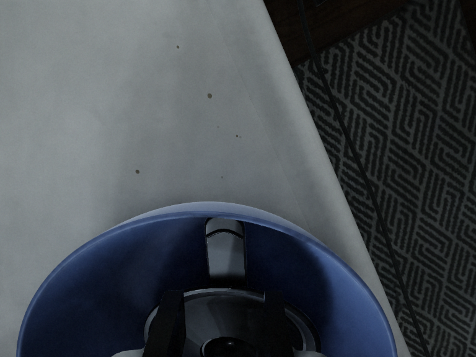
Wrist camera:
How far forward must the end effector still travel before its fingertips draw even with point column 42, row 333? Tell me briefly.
Around 24 millimeters forward.

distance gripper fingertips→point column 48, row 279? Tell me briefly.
About 73 millimeters straight-line.

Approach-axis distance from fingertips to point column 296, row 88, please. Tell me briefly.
Approximately 83 millimeters.

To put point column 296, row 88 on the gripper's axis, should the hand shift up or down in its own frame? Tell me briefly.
Move up.

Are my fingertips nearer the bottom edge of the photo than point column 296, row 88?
Yes.

